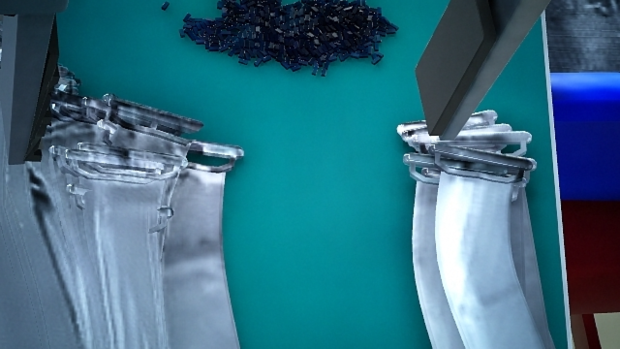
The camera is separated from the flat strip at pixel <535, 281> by 62.4 centimeters.
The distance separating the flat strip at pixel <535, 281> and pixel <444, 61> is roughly 15.8 centimeters.
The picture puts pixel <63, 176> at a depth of 61.3 centimeters.
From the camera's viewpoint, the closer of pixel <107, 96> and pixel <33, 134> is pixel <33, 134>.
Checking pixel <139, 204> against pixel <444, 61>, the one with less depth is pixel <444, 61>.
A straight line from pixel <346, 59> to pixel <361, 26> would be 1.4 centimeters long.
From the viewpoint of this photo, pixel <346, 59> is 68.4 centimeters away.
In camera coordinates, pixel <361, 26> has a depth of 69.0 centimeters.
